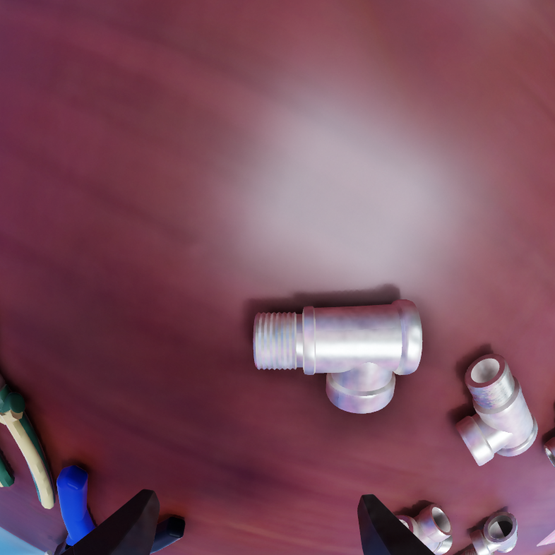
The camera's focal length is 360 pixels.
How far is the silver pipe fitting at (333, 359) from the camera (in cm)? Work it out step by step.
True size ≈ 5.3 cm
Edge pixels: (255, 365), (421, 353)
Size in the image = √((421 − 255)² + (365 − 353)²) = 166 px
Distance = focal length × true size / size in the image = 360 × 5.3 / 166 = 11.5 cm
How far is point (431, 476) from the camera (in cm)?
16.1
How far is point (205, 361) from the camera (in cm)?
13.4
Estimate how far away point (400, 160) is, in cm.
10.9
